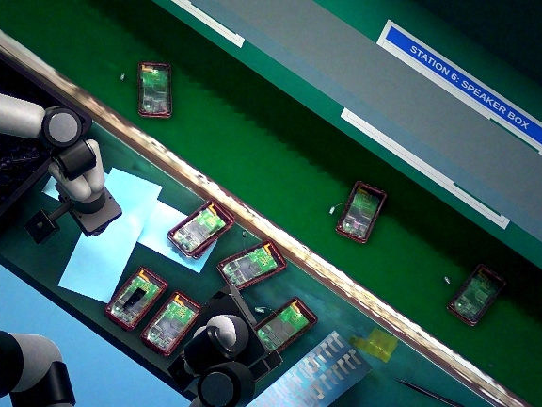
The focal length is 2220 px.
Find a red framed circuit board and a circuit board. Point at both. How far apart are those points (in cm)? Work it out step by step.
Red framed circuit board: at (150, 74), depth ~ 386.4 cm
Circuit board: at (367, 213), depth ~ 379.7 cm
Difference in the image plane ~ 44.5 cm
Depth difference = 386.4 - 379.7 = 6.7 cm
Distance = sqrt(difference in the image plane**2 + depth difference**2) = sqrt(44.5**2 + 6.7**2) = 45.0 cm
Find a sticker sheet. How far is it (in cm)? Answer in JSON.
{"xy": [342, 373], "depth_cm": 363.1}
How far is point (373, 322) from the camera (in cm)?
369.0
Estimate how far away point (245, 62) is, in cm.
335.5
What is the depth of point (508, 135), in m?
2.933
